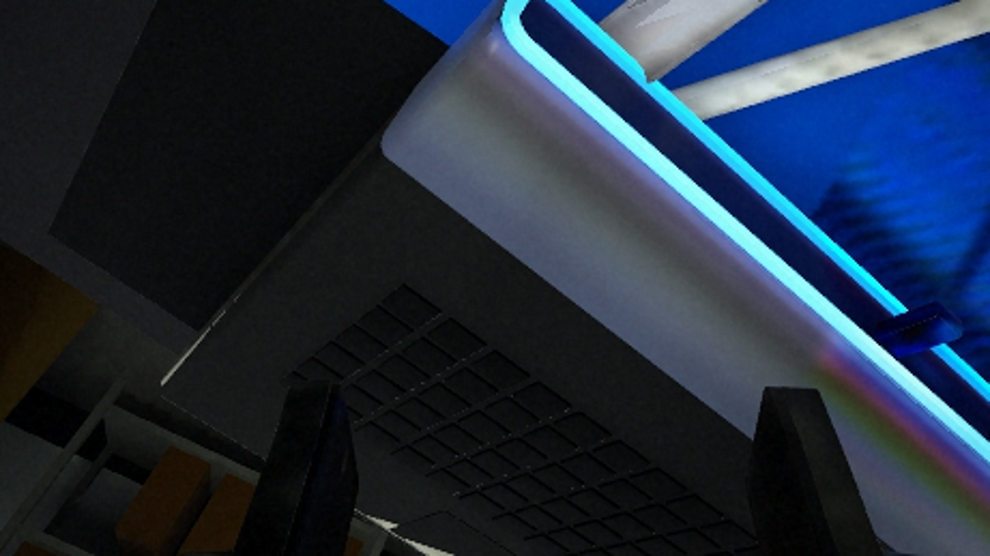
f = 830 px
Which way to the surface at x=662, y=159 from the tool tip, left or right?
right
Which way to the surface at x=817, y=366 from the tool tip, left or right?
right
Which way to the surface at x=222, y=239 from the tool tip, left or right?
left
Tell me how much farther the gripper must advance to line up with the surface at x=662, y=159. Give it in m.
0.087
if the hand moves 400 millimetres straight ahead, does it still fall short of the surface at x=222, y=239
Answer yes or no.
No
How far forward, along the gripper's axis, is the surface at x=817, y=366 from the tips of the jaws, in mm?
85
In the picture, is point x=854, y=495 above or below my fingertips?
Below
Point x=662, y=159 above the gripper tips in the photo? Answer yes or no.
Yes
